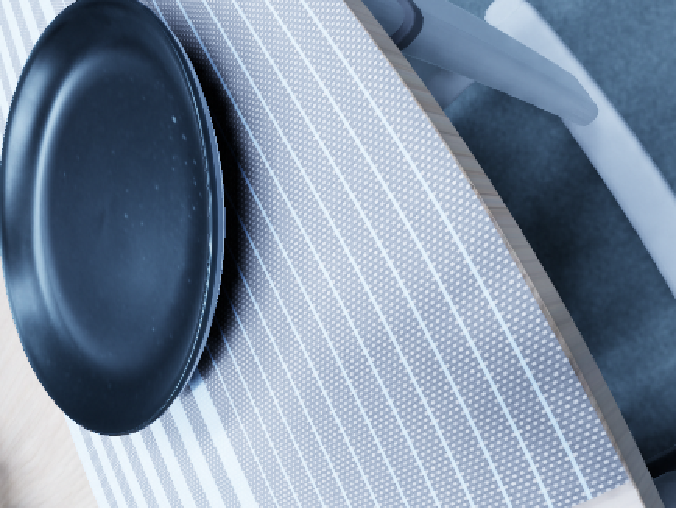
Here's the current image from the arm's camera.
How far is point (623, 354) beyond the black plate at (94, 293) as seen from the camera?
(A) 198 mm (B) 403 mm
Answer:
(B)
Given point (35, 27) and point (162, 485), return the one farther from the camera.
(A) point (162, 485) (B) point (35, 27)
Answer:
(B)
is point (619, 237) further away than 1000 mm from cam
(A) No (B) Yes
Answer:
(A)
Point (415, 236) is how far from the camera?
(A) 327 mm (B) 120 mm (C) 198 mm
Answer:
(C)
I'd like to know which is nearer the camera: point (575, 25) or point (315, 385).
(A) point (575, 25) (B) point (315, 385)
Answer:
(B)
